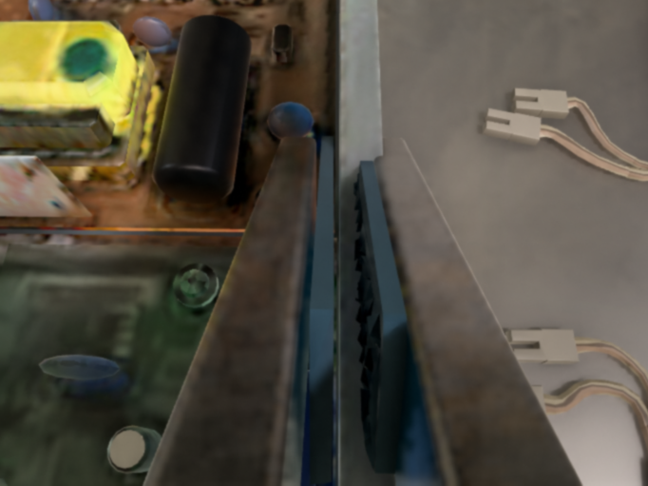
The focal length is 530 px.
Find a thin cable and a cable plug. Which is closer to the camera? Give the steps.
Thin cable: at (557, 405), depth ≈ 10.5 cm
Cable plug: at (512, 126), depth ≈ 13.0 cm
Depths: 10.5 < 13.0
Closer to the camera: thin cable
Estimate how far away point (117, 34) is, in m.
0.106
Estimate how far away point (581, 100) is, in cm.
13.5
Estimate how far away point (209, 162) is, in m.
0.097
